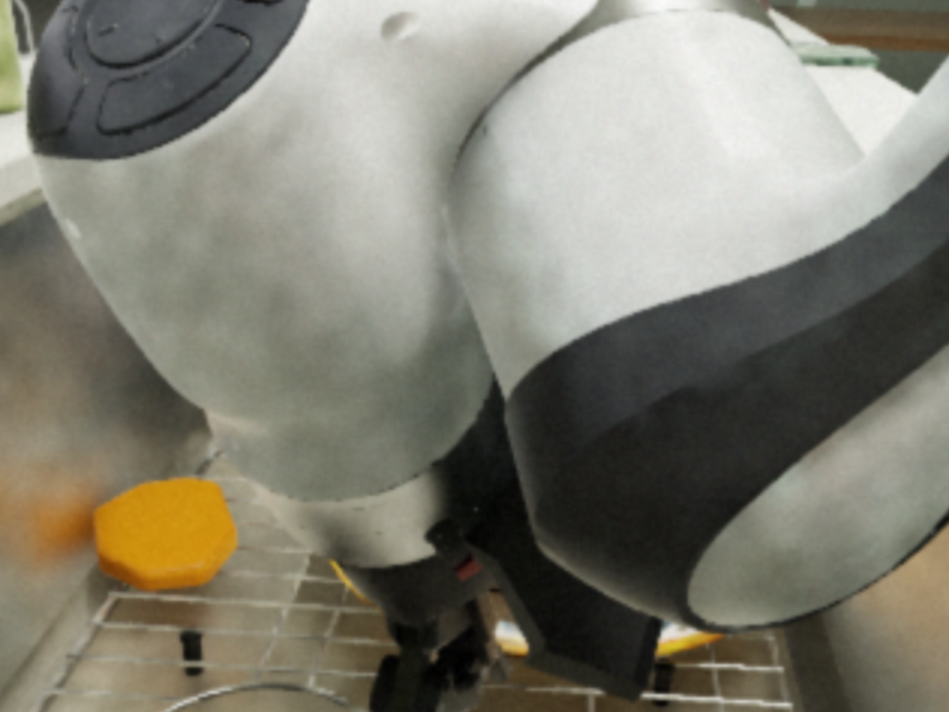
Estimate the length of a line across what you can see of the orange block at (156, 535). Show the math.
Physical size ≈ 7.3 cm
Endpoints: (96, 544), (234, 525)
Size in pixels = √((234 - 96)² + (544 - 525)²) = 139 px
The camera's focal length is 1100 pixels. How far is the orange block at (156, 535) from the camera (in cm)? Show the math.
Distance from the camera = focal length × physical size / size in pixels = 1100 × 7.3 / 139 = 57.8 cm
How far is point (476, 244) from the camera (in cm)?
24.4
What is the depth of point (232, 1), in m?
0.207
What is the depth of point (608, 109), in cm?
22.2
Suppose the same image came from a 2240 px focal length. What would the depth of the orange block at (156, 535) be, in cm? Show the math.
Distance from the camera = focal length × physical size / size in pixels = 2240 × 7.3 / 139 = 117.6 cm
